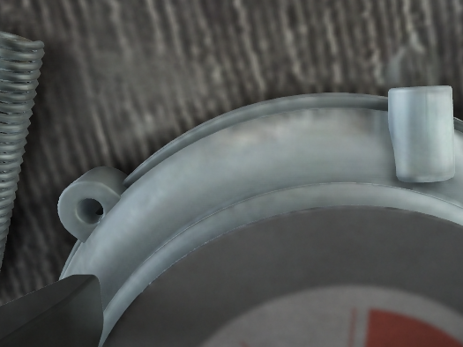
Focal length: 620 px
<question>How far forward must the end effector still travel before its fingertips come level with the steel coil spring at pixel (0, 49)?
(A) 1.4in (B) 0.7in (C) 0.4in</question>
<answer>(A) 1.4in</answer>
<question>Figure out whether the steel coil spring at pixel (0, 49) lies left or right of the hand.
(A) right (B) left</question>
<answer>(B) left</answer>
